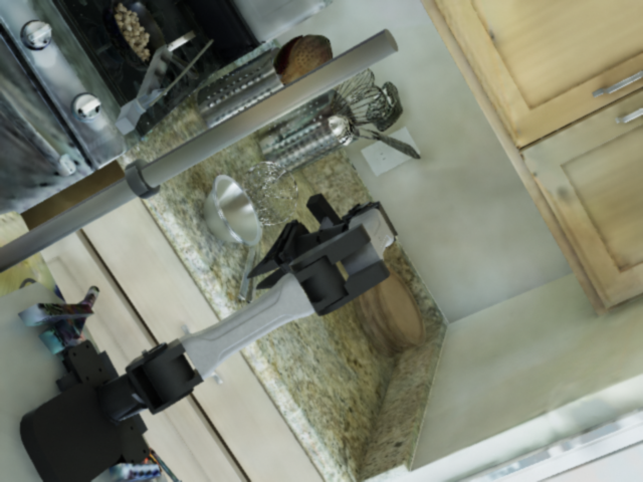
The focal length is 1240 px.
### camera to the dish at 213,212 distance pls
7.2 ft

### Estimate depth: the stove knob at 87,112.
6.6 ft

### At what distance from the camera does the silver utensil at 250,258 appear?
7.5 ft

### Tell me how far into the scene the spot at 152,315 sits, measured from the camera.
7.3 ft

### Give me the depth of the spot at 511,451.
7.2 ft

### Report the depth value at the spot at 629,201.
7.5 ft

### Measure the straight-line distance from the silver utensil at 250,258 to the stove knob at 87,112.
1.4 ft

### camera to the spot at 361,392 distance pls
8.2 ft

